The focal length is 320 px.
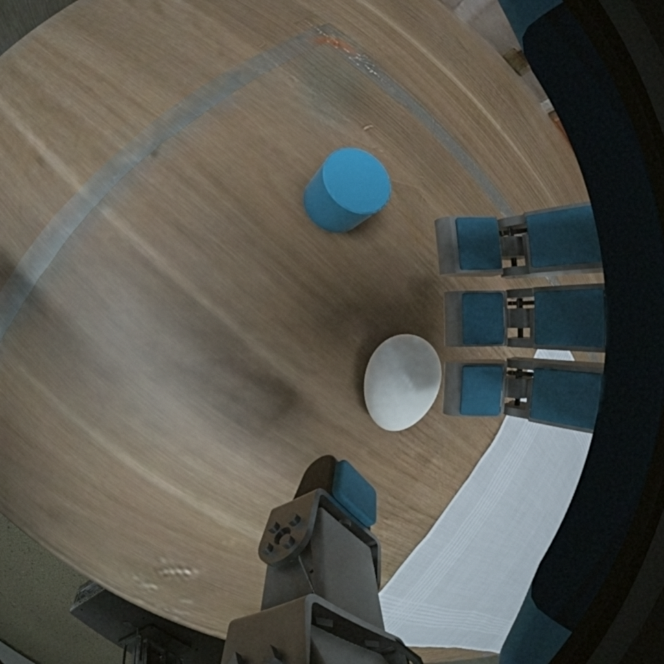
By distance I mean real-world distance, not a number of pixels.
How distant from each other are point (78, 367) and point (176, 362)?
0.062 m

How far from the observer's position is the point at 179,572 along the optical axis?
162mm

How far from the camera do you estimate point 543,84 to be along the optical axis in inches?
0.39

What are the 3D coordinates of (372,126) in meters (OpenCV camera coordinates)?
(0.032, -0.161, 0.219)

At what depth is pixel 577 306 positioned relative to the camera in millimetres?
99

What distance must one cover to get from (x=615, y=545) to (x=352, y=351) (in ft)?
0.620

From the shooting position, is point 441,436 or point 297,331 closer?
point 297,331

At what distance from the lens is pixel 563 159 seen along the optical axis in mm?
337

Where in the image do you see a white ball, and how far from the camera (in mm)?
(394, 377), 175 mm

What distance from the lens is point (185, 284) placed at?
17.2cm

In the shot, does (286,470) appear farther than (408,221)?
No

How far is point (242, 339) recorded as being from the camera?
18.4 cm

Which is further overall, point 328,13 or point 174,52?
point 328,13

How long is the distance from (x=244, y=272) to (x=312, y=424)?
103 millimetres

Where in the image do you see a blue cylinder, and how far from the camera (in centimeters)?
(364, 179), 17.0 centimeters

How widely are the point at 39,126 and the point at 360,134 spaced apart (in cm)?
24.2

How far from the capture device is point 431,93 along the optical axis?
0.803ft

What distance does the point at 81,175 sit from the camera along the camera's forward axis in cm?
14.4

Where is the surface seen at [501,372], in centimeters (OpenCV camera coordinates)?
(7.3, 1.7, 12.5)
